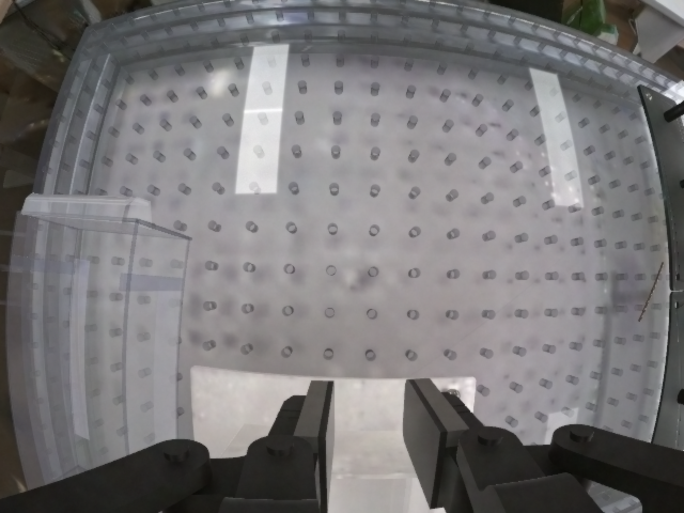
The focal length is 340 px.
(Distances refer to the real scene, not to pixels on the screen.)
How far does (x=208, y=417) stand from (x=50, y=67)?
1.25 meters

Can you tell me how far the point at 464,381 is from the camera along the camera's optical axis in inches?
7.41

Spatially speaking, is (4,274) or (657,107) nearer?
(657,107)

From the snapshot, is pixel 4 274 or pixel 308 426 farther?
pixel 4 274

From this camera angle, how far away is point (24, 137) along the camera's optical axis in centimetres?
101.5

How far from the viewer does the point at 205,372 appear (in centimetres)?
18.8

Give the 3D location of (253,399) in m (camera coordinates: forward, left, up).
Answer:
(0.187, 0.053, -0.085)

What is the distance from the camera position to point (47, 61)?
0.67 m

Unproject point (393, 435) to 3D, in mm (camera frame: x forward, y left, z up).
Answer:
(178, -30, -104)

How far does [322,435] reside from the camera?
2.45 inches

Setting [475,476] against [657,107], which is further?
[657,107]

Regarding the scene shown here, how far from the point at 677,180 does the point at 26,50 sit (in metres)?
1.43

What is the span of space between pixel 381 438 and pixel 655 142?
33.8cm

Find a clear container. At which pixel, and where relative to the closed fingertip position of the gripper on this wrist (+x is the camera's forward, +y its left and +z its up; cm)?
(104, 409), offset (9.3, 17.8, -6.2)

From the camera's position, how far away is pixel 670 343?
0.19 metres

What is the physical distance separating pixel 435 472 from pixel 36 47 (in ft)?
4.15

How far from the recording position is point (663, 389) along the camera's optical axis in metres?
0.19

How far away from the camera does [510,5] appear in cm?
74.6
